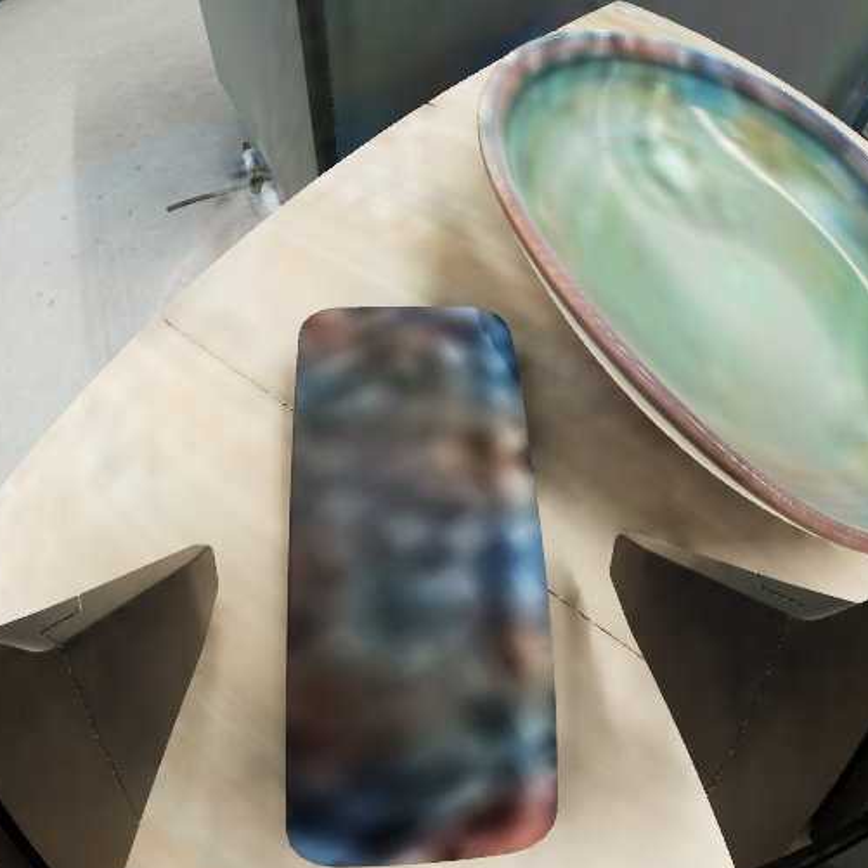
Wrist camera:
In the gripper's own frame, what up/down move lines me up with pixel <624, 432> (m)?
Move 0.020 metres up.

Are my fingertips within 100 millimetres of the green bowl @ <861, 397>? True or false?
False

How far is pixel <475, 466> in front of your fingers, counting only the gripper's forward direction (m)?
That'd be 0.010 metres.

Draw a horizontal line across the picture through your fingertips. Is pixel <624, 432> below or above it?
In the picture, pixel <624, 432> is above the fingertips.

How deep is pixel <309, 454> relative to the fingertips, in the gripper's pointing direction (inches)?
Still 0.5 inches.

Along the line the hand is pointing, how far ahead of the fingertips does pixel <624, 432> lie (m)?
Close to 0.038 metres.

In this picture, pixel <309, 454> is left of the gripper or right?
Should be left.

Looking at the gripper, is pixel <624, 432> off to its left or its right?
Pretty sure it's right.

